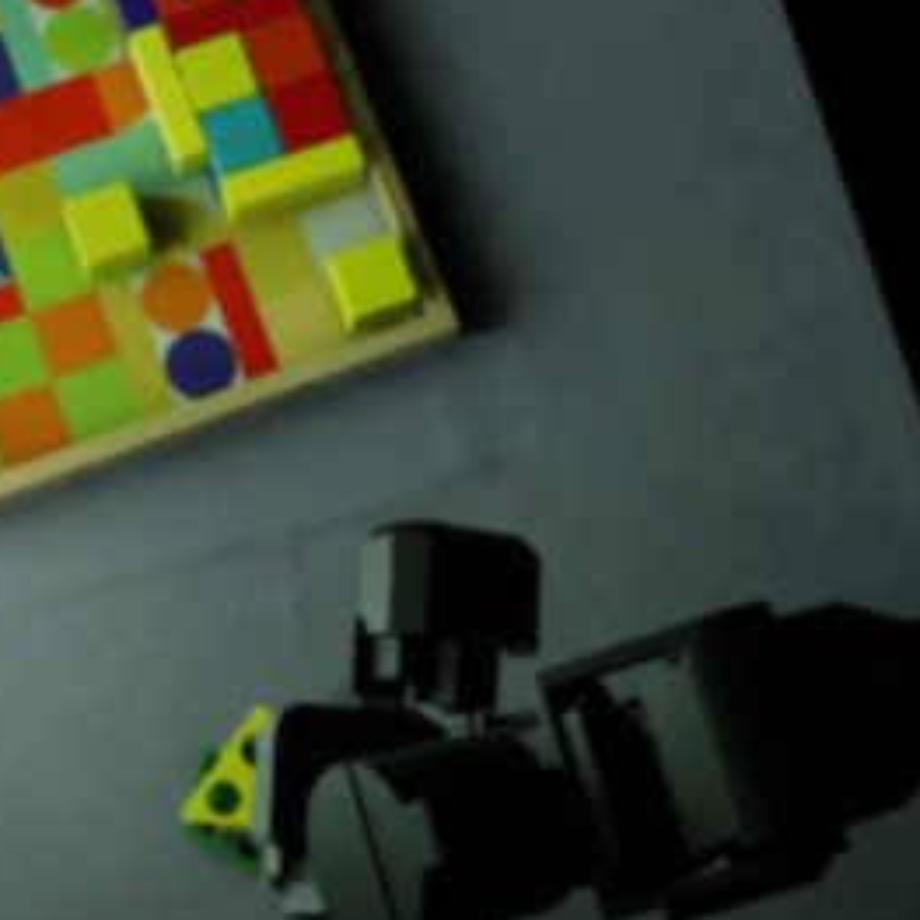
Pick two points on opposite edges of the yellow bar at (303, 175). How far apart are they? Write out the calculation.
Real size ≈ 6.1 cm
Edge pixels: (224, 202), (363, 155)
Size in the image = sqrt((363 - 224)^2 + (202 - 155)^2) = 147 px
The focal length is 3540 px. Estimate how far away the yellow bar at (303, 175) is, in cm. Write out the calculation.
Distance from the camera = focal length * real size / size in the image = 3540 * 6.1 / 147 = 146.9 cm
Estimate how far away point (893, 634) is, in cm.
104.1
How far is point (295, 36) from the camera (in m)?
1.491
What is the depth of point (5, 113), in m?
1.512
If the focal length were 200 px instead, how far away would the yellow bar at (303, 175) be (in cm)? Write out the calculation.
Distance from the camera = focal length * real size / size in the image = 200 * 6.1 / 147 = 8.3 cm
